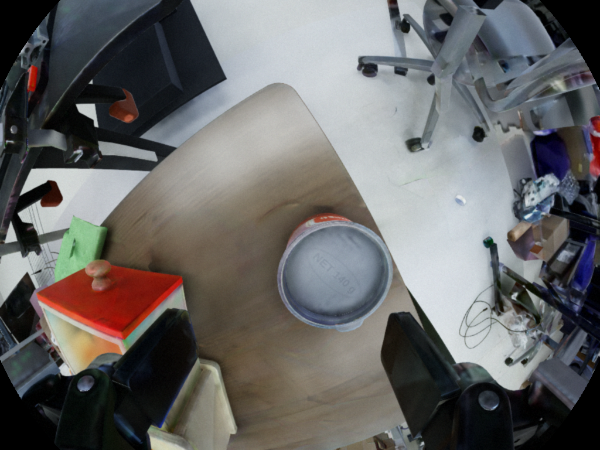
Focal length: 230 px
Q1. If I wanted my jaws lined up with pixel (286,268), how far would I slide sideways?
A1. 0.3 cm left

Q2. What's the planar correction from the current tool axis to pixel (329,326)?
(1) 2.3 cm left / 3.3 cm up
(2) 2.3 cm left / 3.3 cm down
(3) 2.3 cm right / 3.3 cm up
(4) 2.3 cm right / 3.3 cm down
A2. 4

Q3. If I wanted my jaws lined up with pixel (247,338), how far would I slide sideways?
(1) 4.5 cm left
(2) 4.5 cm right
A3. 1

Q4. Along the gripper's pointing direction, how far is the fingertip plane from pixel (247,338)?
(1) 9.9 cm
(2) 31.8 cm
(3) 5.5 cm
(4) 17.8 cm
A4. 1

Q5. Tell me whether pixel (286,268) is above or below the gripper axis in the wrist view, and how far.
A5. 0.2 cm up

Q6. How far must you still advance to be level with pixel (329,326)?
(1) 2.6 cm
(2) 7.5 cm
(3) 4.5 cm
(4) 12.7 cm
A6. 3

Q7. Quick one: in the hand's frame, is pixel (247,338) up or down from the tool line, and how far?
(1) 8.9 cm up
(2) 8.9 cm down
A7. 2

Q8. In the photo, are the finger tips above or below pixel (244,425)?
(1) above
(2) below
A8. 1

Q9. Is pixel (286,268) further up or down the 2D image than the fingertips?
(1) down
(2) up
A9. 2

